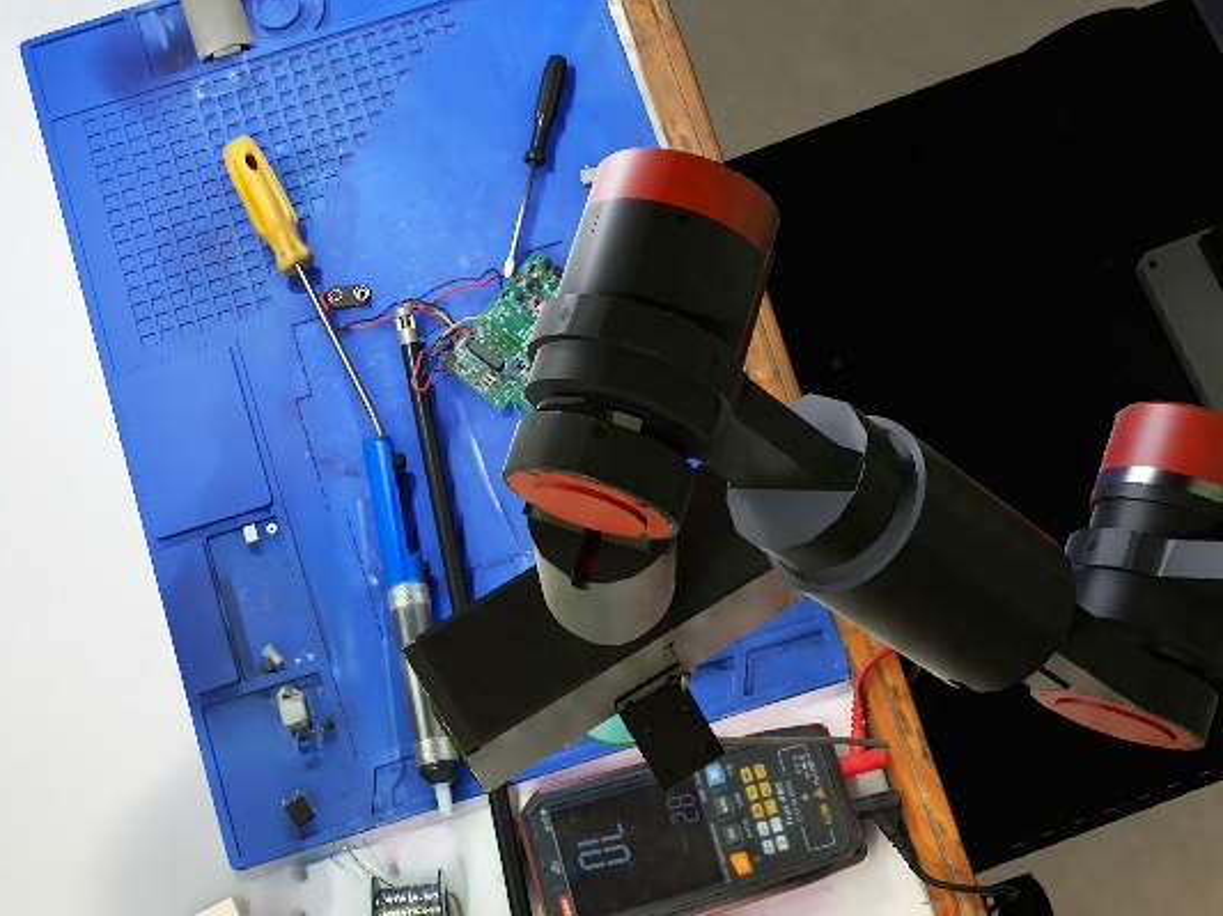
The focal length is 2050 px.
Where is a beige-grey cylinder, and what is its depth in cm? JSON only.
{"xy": [219, 35], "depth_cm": 104.7}
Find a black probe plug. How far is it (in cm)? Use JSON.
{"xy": [886, 804], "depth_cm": 90.1}
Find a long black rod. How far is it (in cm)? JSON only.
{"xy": [457, 581], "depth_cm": 94.5}
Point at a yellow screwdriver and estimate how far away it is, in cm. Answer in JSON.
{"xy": [246, 175], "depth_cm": 100.8}
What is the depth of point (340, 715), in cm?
94.1
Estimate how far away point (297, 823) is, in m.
0.925
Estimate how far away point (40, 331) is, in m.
1.017
